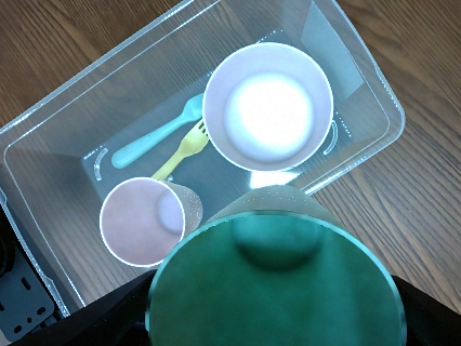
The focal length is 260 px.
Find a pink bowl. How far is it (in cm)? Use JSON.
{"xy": [293, 100], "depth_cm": 27.8}
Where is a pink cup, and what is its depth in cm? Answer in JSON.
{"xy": [157, 224], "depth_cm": 29.6}
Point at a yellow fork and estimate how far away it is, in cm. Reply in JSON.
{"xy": [197, 138], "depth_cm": 30.1}
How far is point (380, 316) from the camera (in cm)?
8.5
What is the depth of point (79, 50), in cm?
32.4
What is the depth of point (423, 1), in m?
0.290
